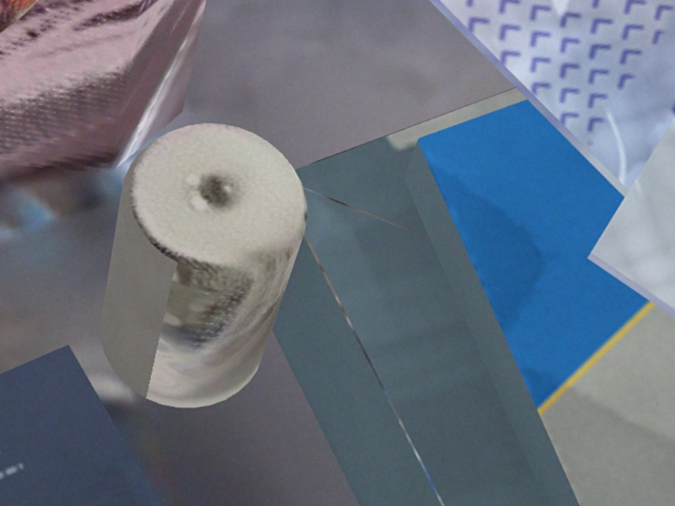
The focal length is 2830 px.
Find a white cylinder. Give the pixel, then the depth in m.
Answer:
[183, 264], 0.759 m

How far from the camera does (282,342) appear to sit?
839 mm

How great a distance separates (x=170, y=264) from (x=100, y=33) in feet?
0.254

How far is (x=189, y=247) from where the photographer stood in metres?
0.762

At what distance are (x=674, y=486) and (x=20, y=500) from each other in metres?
0.187

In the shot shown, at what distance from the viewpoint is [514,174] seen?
2.585ft

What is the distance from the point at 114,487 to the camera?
0.810m

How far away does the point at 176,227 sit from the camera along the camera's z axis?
30.10 inches

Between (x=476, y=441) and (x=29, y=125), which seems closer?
(x=476, y=441)

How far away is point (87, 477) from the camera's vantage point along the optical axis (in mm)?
810

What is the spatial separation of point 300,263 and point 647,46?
115 mm

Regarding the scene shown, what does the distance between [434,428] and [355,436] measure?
0.139 feet

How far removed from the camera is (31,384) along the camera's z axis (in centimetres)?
82.1

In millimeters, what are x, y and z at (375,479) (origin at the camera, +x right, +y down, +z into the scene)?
(11, 64, 801)

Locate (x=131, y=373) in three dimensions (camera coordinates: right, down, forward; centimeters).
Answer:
(-6.0, 3.5, 82.1)

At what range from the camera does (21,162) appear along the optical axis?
85.7 centimetres

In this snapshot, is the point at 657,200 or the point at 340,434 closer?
the point at 657,200

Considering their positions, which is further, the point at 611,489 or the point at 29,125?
the point at 29,125
